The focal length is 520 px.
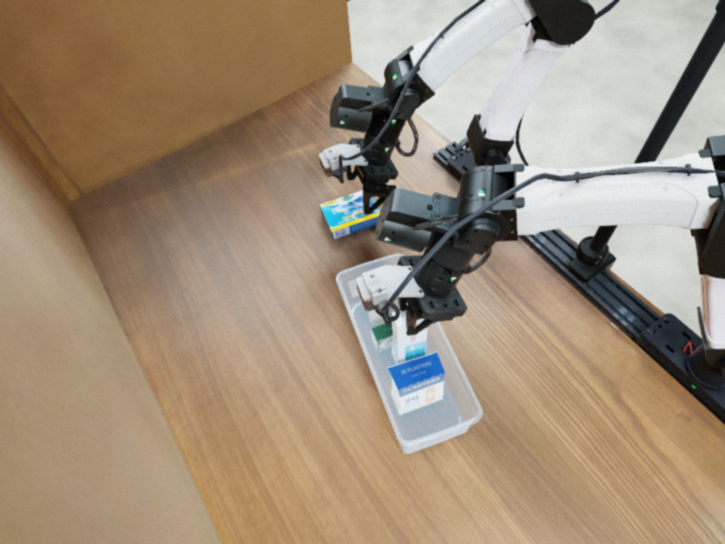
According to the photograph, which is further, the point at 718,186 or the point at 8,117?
the point at 8,117

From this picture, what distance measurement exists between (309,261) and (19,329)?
588mm

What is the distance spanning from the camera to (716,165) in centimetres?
53.3

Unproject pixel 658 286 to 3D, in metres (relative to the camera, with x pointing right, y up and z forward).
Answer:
(1.002, -0.048, 1.784)

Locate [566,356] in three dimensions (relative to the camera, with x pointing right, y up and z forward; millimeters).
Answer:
(346, -144, 888)

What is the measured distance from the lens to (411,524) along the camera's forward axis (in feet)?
2.50

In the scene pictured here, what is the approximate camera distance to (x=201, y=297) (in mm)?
1000

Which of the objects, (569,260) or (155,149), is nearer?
(569,260)

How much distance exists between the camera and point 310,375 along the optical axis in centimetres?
89.8

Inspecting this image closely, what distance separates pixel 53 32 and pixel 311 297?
665mm

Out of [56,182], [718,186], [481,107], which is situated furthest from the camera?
[481,107]

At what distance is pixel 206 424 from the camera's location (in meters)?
0.86

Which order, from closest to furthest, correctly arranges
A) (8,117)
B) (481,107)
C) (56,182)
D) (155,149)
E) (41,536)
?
(41,536) < (8,117) < (56,182) < (155,149) < (481,107)

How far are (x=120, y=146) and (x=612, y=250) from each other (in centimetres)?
162.2

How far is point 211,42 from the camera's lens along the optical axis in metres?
1.10

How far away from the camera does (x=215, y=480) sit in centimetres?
81.2

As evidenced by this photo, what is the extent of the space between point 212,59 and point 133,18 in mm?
186

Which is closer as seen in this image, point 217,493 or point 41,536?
point 41,536

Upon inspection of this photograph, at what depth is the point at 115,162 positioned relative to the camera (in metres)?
1.16

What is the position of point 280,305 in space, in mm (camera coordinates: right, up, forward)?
(-155, -64, 978)

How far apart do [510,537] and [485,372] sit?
0.25 metres

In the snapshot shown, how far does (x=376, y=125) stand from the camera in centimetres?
88.6

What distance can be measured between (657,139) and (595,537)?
56.6 cm
